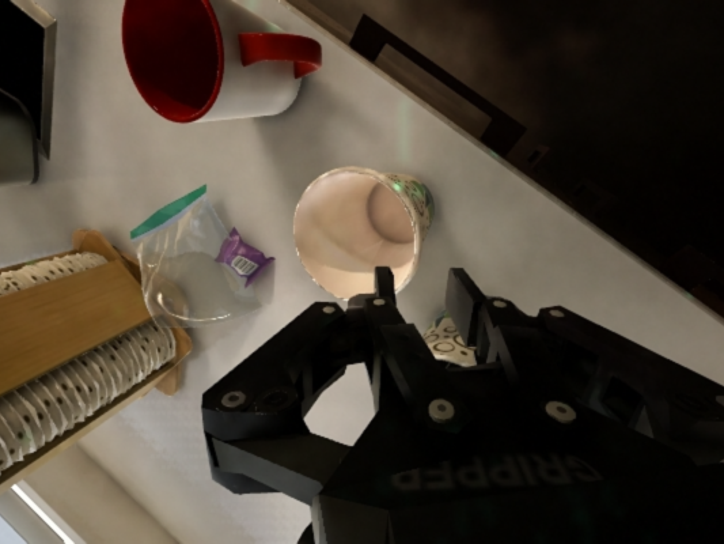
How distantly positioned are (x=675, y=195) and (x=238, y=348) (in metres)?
1.14

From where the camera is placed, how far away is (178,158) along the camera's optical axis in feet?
1.30

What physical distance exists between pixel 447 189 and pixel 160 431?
674mm

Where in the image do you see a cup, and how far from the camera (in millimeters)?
(359, 203), 301 millimeters

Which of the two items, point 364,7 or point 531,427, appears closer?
point 531,427

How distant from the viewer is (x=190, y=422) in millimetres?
587

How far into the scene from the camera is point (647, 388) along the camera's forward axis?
9.4 centimetres

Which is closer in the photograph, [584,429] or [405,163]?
[584,429]

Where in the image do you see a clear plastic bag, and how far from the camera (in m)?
(203, 280), 0.411 m

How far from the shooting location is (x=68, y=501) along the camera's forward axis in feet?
2.44

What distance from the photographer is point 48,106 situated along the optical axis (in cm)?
45.0

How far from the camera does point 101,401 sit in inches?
15.86

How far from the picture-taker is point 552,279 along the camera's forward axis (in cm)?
28.9

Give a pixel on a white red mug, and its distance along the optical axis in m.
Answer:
(201, 83), 0.293 m

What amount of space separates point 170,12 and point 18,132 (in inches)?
15.22

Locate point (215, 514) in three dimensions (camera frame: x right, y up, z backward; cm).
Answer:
(-28.7, -47.4, -67.0)

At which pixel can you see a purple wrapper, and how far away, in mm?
(253, 263), 396 mm

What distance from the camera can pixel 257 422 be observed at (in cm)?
7.7

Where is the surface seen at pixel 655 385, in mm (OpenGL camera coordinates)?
(76, -29, -90)

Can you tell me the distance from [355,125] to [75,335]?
0.38m

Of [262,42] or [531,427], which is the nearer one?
[531,427]
